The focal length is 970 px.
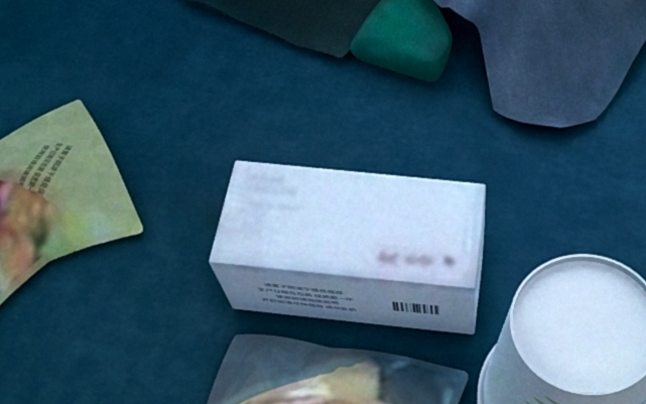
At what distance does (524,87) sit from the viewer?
55.8 centimetres

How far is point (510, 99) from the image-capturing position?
0.558 metres

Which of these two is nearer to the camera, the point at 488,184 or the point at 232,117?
the point at 488,184

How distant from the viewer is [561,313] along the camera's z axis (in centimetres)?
36.5

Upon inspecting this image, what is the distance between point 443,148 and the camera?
557 millimetres

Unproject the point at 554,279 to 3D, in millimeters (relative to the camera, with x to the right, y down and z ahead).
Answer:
(91, 30, 373)

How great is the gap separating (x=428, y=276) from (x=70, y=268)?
21.3 centimetres

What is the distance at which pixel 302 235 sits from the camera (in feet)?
1.554

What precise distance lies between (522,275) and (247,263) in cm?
14.8

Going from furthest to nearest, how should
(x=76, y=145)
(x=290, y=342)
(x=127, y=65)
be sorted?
(x=127, y=65) → (x=76, y=145) → (x=290, y=342)

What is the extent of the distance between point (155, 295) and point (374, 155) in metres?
0.147

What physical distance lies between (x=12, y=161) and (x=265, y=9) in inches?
7.04

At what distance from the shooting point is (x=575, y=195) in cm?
53.0

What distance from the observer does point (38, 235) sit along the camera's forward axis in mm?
552

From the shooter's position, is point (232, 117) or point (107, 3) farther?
point (107, 3)

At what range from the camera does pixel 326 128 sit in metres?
0.574

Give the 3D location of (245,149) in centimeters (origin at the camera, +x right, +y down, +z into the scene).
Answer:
(-4.6, -3.1, 57.4)
